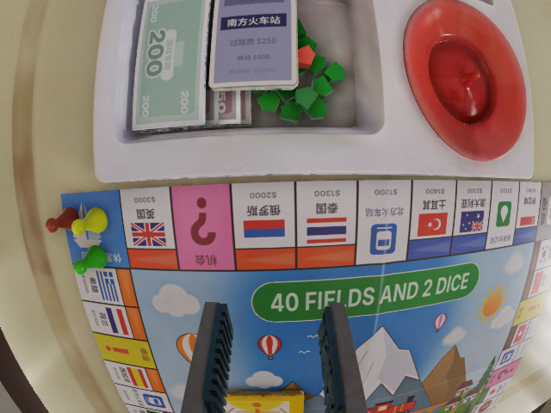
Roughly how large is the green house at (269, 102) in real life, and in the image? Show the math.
Physical size ~ 1.1 cm
Opposite edges: (265, 93), (275, 112)
Apparent size = sqrt((275 - 265)**2 + (112 - 93)**2) = 21 px
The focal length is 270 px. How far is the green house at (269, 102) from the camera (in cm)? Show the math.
Distance = focal length * physical size / apparent size = 270 * 1.1 / 21 = 14.1 cm
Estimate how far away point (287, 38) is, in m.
0.115
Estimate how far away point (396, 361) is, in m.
0.176
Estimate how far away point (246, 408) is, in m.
0.174
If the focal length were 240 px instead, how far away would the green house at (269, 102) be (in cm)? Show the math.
Distance = focal length * physical size / apparent size = 240 * 1.1 / 21 = 12.6 cm
